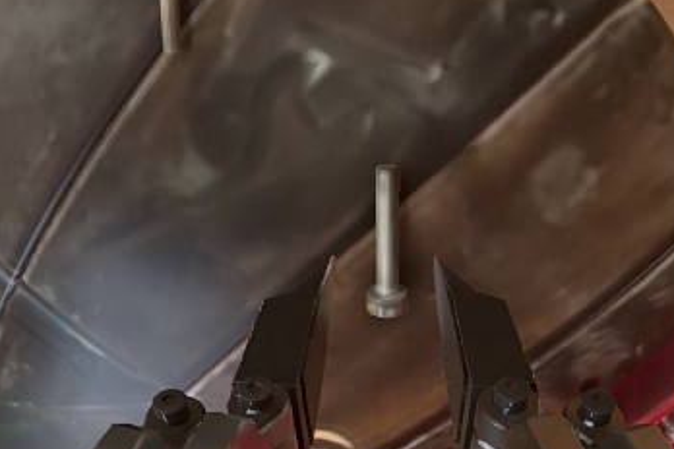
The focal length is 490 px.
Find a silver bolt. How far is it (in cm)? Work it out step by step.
Position in the image: (392, 299)
Opposite edges: (387, 164), (387, 317)
Apparent size = 317 - 164 = 153 px
Physical size: about 4.4 cm
Distance = focal length * physical size / apparent size = 490 * 4.4 / 153 = 14.1 cm
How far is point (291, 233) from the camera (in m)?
0.142
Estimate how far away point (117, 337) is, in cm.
15.9
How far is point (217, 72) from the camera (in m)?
0.124
